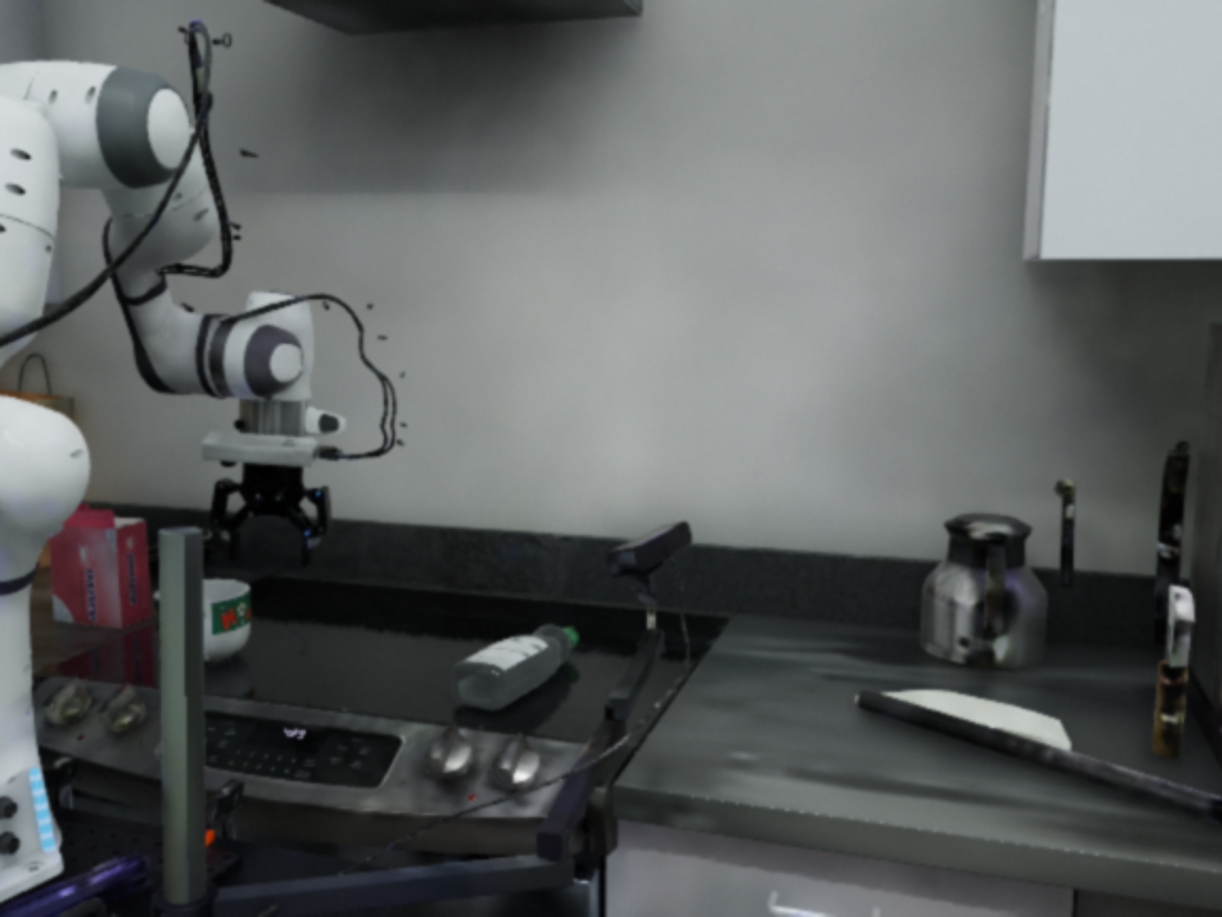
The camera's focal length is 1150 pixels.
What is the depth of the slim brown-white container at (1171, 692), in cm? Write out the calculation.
True span ≈ 18.8 cm
Edge pixels: (1165, 757), (1181, 588)
Span in the image = √((1181 − 1165)² + (757 − 588)²) = 170 px
Depth = focal length × true span / span in the image = 1150 × 18.8 / 170 = 127.2 cm
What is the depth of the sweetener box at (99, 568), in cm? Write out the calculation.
True span ≈ 17.3 cm
Edge pixels: (96, 509), (103, 626)
Span in the image = √((103 − 96)² + (626 − 509)²) = 117 px
Depth = focal length × true span / span in the image = 1150 × 17.3 / 117 = 170.0 cm
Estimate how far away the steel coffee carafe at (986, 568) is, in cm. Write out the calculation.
True span ≈ 20.8 cm
Edge pixels: (980, 668), (990, 514)
Span in the image = √((990 − 980)² + (668 − 514)²) = 154 px
Depth = focal length × true span / span in the image = 1150 × 20.8 / 154 = 155.3 cm
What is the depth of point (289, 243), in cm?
193.6
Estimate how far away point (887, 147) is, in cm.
163.2
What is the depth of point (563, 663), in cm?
151.6
